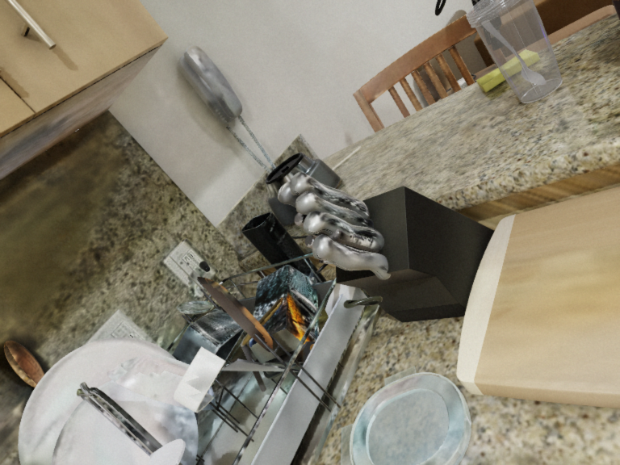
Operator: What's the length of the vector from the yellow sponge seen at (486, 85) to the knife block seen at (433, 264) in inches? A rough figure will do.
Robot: approximately 21 in
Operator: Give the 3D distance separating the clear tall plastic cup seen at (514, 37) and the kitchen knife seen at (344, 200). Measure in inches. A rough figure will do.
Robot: approximately 17 in
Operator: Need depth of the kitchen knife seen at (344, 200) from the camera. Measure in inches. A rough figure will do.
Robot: approximately 23 in
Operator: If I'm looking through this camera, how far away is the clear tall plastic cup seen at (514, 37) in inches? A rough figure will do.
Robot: approximately 28 in
